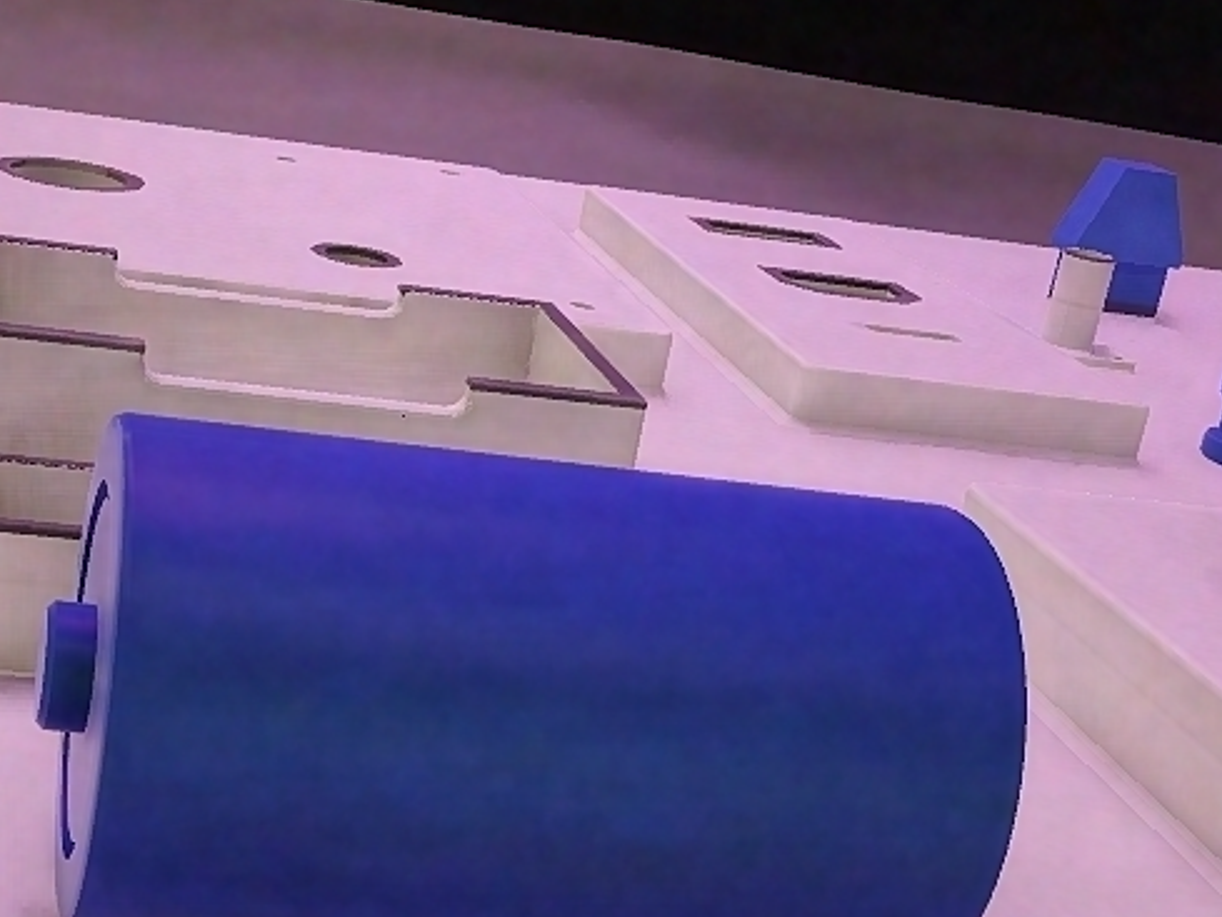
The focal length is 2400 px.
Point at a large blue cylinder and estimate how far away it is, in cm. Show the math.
Position in the image: (775, 758)
Edges: (37, 668), (1026, 734)
Size in pixels = sqrt((1026 - 37)^2 + (734 - 668)^2) = 991 px
Actual size: about 6.2 cm
Distance from the camera = focal length * actual size / size in pixels = 2400 * 6.2 / 991 = 15.0 cm
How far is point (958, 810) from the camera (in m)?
0.15
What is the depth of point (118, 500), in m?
0.14
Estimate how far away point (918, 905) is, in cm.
15.2
